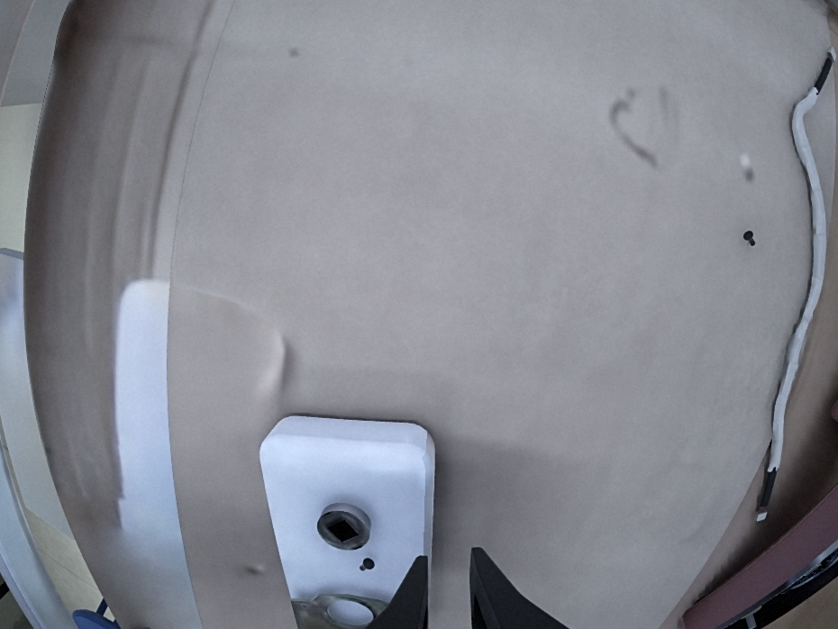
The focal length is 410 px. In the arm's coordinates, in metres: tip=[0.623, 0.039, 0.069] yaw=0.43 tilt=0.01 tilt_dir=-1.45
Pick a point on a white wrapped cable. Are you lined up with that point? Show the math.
White wrapped cable: pixel (820, 231)
Where the gripper would land: (445, 474)
Gap right in the picture ≈ 0.186 m
Gap up in the picture ≈ 0.112 m
Picture right, in the arm's axes = (cos(yaw), sin(yaw)) = (cos(0.43), sin(0.43)) = (0.909, 0.417)
Picture up, in the arm's axes = (-sin(yaw), cos(yaw)) = (-0.417, 0.909)
Move = gap right × picture right + gap up × picture up = 0.186 × (0.909, 0.417) + 0.112 × (-0.417, 0.909) = (0.122, 0.179) m
New position = tip + move = (0.623, 0.039) + (0.122, 0.179) = (0.745, 0.218) m
Distance to move = √(0.122² + 0.179²) = 0.217 m
Lined up (within 0.02 m)? 0.217 ≥ 0.02, so no
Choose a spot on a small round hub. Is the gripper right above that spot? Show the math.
Small round hub: pixel (350, 526)
Where the gripper would land: (445, 474)
Gap right in the picture ≈ -0.036 m
Gap up in the picture ≈ -0.009 m
Picture right, in the arm's axes = (cos(yaw), sin(yaw)) = (cos(0.43), sin(0.43)) = (0.909, 0.417)
Picture up, in the arm's axes = (-sin(yaw), cos(yaw)) = (-0.417, 0.909)
Move = gap right × picture right + gap up × picture up = -0.036 × (0.909, 0.417) + (-0.009) × (-0.417, 0.909) = (-0.029, -0.023) m
New position = tip + move = (0.623, 0.039) + (-0.029, -0.023) = (0.594, 0.016) m
Distance to move = √((-0.029)² + (-0.023)²) = 0.037 m
Lined up (within 0.02 m)? 0.037 ≥ 0.02, so no
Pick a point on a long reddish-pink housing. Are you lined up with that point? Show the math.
Long reddish-pink housing: pixel (779, 575)
Where the gripper would land: (445, 474)
Gap right in the picture ≈ 0.184 m
Gap up in the picture ≈ -0.068 m
Picture right, in the arm's axes = (cos(yaw), sin(yaw)) = (cos(0.43), sin(0.43)) = (0.909, 0.417)
Picture up, in the arm's axes = (-sin(yaw), cos(yaw)) = (-0.417, 0.909)
Move = gap right × picture right + gap up × picture up = 0.184 × (0.909, 0.417) + (-0.068) × (-0.417, 0.909) = (0.196, 0.015) m
New position = tip + move = (0.623, 0.039) + (0.196, 0.015) = (0.819, 0.054) m
Distance to move = √(0.196² + 0.015²) = 0.197 m
Lined up (within 0.02 m)? 0.197 ≥ 0.02, so no
